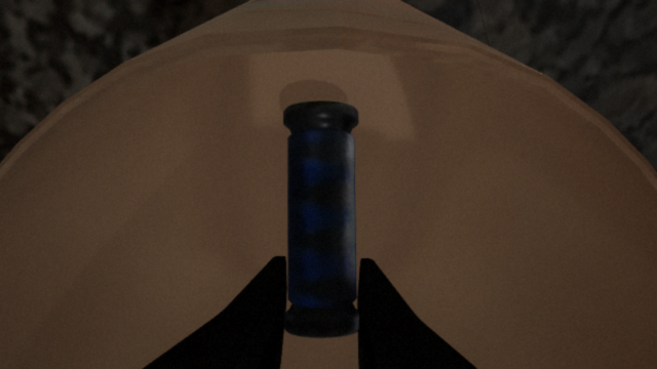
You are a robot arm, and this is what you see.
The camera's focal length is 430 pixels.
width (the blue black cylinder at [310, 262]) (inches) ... 0.7
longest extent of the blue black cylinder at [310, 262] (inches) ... 2.3
